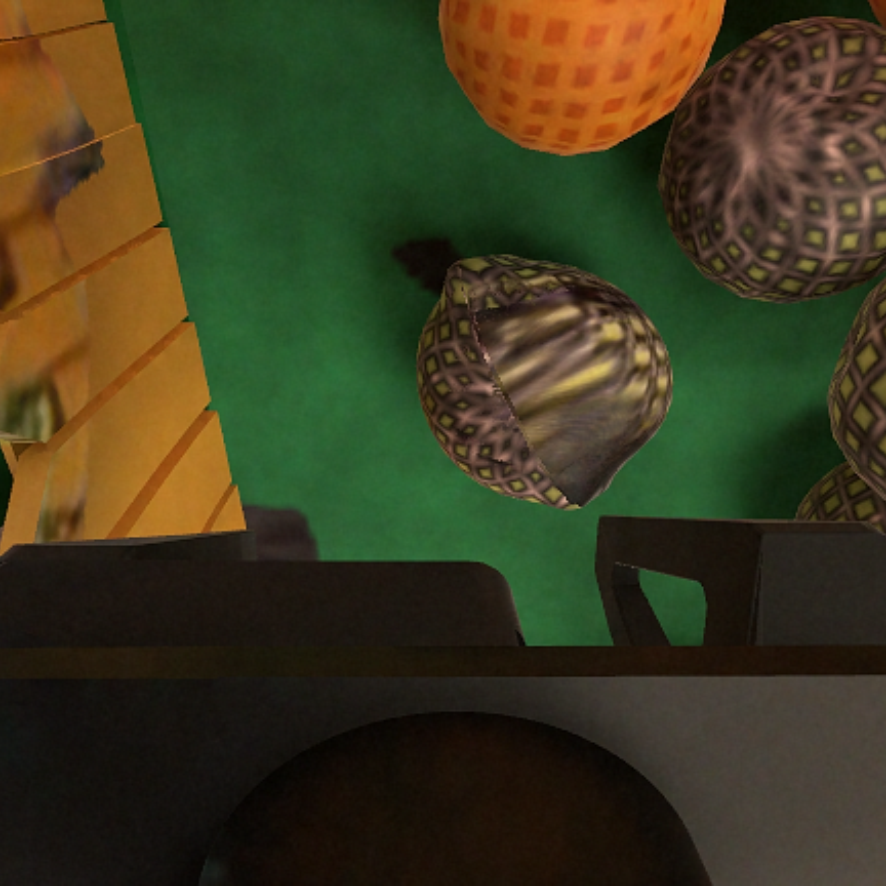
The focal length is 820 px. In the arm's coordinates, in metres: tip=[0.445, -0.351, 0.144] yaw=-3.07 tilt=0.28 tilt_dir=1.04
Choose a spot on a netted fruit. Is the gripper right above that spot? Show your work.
Netted fruit: at (552, 347)
Where the gripper would land: (454, 428)
Error right in the image ≈ 0.026 m
Error up in the image ≈ 0.027 m
Image right, in the arm's axes = (cos(yaw), sin(yaw)) = (cos(-3.07), sin(-3.07)) = (-0.997, -0.072)
Image up, in the arm's axes = (-sin(yaw), cos(yaw)) = (0.072, -0.997)
Move = error right × image right + error up × image up = 0.026 × (-0.997, -0.072) + 0.027 × (0.072, -0.997) = (-0.024, -0.029) m
New position = tip + move = (0.445, -0.351) + (-0.024, -0.029) = (0.421, -0.380) m
Length of the move = √((-0.024)² + (-0.029)²) = 0.038 m
Lined up (within 0.02 m)? 0.038 ≥ 0.02, so no
